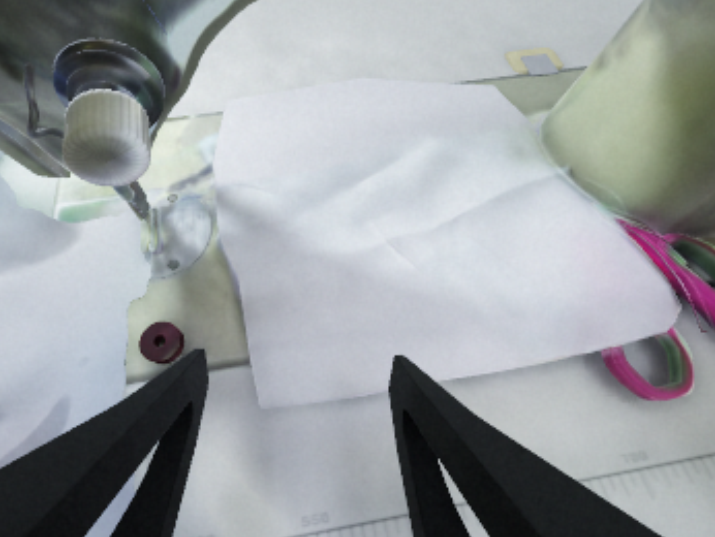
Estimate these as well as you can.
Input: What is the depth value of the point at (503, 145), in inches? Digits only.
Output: 9.8
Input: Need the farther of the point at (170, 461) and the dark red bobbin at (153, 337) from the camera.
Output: dark red bobbin at (153, 337)
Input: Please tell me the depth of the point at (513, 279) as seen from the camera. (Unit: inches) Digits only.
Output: 8.4
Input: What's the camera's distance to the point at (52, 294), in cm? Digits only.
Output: 17.1
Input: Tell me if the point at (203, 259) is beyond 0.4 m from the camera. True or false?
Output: false
